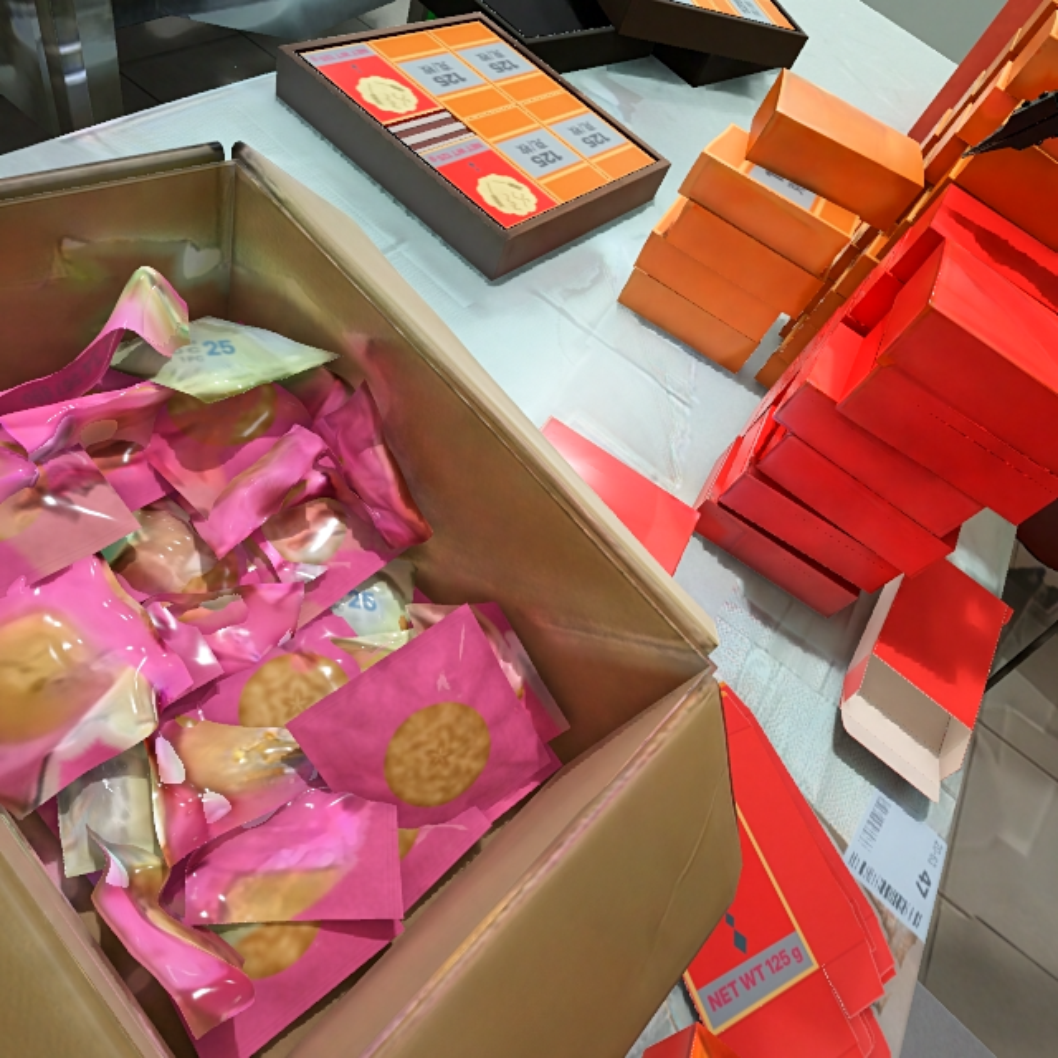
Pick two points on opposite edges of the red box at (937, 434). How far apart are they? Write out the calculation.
Real size ~ 16.4 cm
Edges: (856, 353), (1024, 520)
Size in pixels = sqrt((1024 - 856)**2 + (520 - 353)**2) = 237 px
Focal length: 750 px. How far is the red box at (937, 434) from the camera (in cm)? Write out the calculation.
Distance = focal length * real size / size in pixels = 750 * 16.4 / 237 = 51.9 cm
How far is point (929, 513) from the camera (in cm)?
55.6
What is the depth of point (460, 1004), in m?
0.259
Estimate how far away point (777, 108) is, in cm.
66.4
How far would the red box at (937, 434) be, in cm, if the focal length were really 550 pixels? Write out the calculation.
Distance = focal length * real size / size in pixels = 550 * 16.4 / 237 = 38.1 cm
